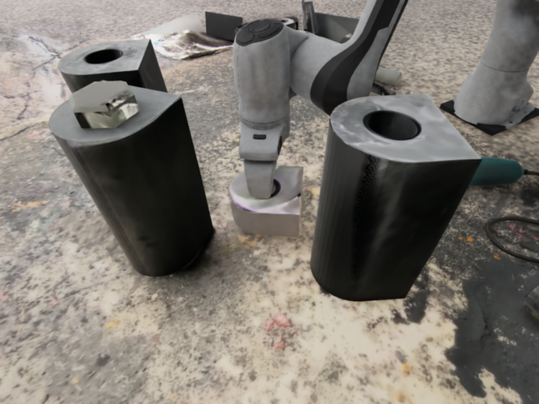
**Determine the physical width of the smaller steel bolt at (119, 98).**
7.3 cm

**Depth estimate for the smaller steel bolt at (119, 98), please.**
38.3 cm

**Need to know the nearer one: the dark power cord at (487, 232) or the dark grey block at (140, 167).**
The dark grey block

